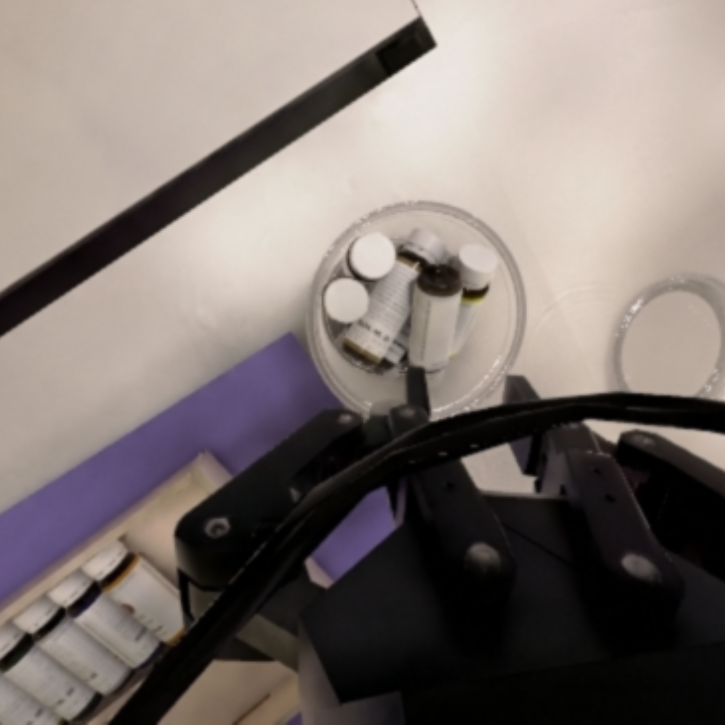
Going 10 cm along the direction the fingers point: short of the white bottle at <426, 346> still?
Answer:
no
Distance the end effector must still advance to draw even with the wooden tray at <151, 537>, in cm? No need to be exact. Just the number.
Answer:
6
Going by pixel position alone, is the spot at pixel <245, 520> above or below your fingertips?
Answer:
below
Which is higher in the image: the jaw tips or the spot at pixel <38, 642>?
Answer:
the jaw tips
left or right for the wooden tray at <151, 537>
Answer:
left
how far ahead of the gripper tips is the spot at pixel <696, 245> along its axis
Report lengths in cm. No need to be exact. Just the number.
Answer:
19
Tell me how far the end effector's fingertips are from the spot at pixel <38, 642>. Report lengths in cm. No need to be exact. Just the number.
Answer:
29
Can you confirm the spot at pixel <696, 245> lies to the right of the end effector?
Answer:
yes
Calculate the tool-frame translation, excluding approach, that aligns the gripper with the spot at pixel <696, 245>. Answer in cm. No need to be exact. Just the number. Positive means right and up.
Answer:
(21, 4)
